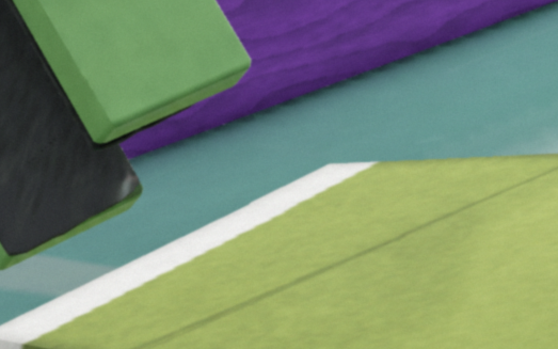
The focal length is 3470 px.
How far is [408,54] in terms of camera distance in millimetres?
824

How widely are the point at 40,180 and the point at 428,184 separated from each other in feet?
0.70

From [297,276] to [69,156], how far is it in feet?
0.55

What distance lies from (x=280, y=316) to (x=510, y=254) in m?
0.04

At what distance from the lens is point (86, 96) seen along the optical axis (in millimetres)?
449

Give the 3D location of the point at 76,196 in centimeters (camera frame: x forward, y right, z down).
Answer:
(49.3, -2.9, 0.3)

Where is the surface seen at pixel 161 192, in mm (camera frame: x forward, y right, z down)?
(763, -26, 4)

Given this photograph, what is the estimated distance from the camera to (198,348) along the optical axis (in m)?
0.63

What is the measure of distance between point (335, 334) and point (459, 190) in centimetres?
7.8

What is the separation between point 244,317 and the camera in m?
0.64

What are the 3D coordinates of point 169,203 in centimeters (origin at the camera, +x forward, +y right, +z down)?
(75.3, -2.4, 0.6)

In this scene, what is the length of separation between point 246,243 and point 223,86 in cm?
22.9

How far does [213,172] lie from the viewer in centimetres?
76.8

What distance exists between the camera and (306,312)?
63.4 centimetres

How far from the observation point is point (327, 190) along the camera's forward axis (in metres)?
0.71

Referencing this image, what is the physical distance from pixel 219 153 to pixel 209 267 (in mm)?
108

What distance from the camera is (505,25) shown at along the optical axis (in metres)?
0.83

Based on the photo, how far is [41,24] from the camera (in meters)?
0.45
